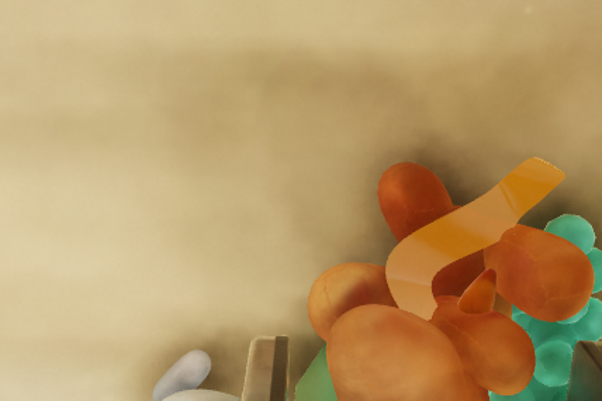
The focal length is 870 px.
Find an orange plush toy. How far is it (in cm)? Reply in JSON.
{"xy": [401, 329], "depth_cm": 14.7}
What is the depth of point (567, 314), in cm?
16.3
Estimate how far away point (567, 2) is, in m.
0.173
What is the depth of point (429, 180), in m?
0.175
